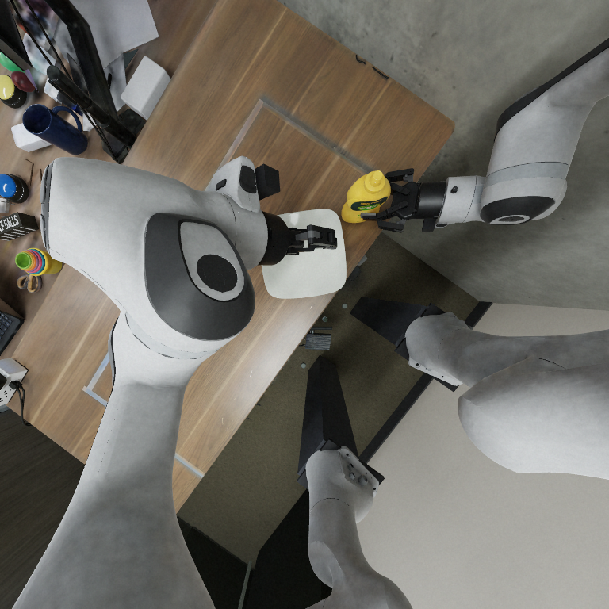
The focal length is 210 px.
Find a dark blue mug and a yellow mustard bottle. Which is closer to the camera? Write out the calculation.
Dark blue mug: at (39, 115), depth ≈ 60.7 cm
Yellow mustard bottle: at (349, 214), depth ≈ 54.6 cm
Comparison: 54.6 < 60.7
Closer: yellow mustard bottle
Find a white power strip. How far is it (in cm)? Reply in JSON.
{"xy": [13, 369], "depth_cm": 66.3}
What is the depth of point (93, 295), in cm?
66.2
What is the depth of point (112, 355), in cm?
21.2
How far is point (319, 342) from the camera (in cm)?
113.8
